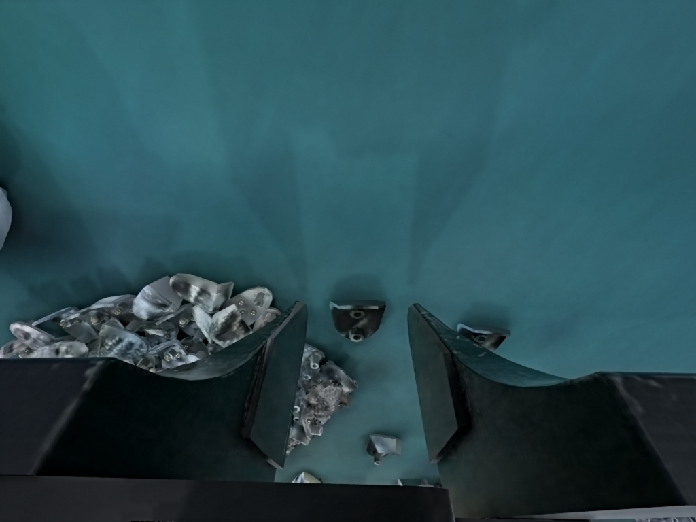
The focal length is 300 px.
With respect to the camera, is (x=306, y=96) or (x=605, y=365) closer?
(x=306, y=96)

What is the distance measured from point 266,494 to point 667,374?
0.147ft

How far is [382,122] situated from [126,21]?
95 millimetres

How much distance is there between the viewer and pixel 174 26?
4.04 inches

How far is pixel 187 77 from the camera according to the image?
11.0 centimetres

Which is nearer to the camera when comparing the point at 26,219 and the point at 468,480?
the point at 468,480

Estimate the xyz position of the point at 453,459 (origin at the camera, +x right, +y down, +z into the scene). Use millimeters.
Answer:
(32, 61, 91)

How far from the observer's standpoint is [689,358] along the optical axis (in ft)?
0.59

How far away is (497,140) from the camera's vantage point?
0.12 meters

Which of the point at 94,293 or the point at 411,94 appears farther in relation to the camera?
the point at 94,293

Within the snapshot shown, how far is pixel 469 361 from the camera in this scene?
0.263 feet

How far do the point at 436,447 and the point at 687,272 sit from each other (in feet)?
0.53

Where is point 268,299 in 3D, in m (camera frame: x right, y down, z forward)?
(-0.042, 0.020, 0.157)

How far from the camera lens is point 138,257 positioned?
147 mm

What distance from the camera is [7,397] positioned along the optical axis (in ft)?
0.11

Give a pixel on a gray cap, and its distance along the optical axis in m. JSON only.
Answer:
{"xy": [151, 302], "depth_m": 0.147}

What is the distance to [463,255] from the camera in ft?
0.48

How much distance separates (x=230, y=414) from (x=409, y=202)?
0.343 feet
